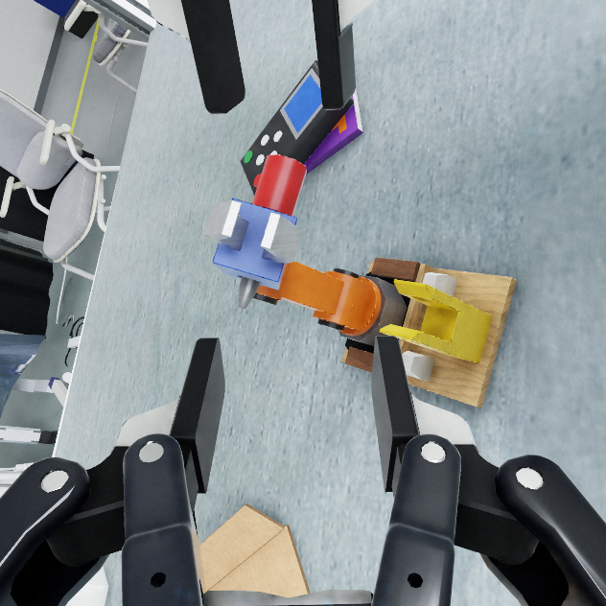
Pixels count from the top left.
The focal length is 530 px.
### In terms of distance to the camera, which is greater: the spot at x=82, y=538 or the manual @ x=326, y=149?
The manual @ x=326, y=149

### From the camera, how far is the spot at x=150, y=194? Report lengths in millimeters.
Approximately 686 mm

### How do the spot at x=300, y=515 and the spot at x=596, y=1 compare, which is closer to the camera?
The spot at x=596, y=1

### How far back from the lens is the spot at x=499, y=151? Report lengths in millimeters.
Approximately 314 mm

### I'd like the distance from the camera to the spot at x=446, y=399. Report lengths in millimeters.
Approximately 299 mm

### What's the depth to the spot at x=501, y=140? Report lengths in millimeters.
Approximately 315 mm

